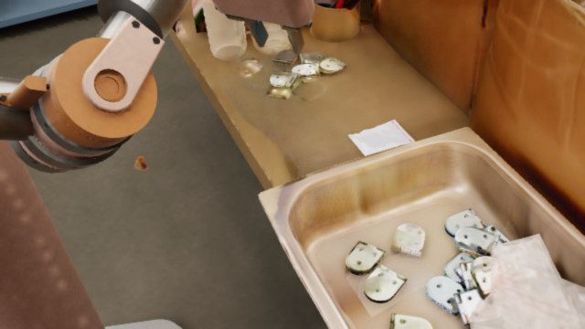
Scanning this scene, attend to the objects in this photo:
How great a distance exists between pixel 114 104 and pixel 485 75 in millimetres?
487

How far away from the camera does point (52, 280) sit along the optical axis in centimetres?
85.2

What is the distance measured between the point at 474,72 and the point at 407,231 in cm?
25.1

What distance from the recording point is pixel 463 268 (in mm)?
600

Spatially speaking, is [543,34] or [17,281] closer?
[543,34]

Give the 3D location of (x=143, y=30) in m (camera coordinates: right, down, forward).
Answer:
(-0.093, -0.084, 0.369)

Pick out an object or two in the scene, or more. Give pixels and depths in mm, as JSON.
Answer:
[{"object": "stray hinge", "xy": [281, 77], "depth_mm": 901}, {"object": "silver hinge", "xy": [451, 265], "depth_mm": 616}]

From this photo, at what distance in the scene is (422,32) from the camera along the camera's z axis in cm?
83.0

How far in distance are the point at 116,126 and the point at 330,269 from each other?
1.126 ft

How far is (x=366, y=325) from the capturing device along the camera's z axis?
577mm

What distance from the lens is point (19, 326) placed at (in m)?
0.842

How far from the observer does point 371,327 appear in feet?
1.886

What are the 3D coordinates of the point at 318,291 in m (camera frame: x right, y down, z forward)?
(0.024, 0.114, 0.533)

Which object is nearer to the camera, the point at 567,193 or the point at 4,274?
the point at 567,193

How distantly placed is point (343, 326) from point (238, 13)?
1.503 ft

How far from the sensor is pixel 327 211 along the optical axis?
65.8 cm

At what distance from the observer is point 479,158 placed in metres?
0.656

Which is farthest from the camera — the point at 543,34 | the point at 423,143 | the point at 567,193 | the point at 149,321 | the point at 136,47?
the point at 149,321
